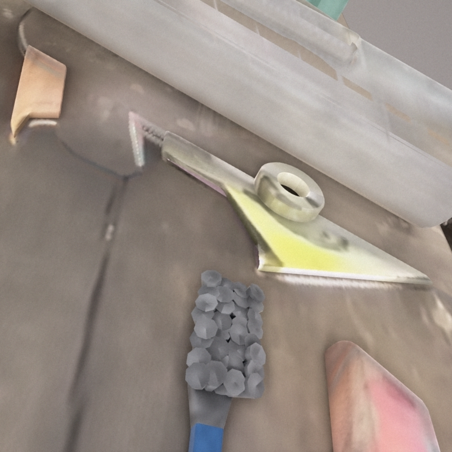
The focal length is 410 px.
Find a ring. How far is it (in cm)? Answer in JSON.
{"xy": [299, 206], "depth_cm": 14.5}
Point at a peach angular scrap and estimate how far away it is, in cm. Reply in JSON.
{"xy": [33, 89], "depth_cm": 14.4}
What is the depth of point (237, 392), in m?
0.088
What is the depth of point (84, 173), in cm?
13.1
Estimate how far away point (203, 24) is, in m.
0.146
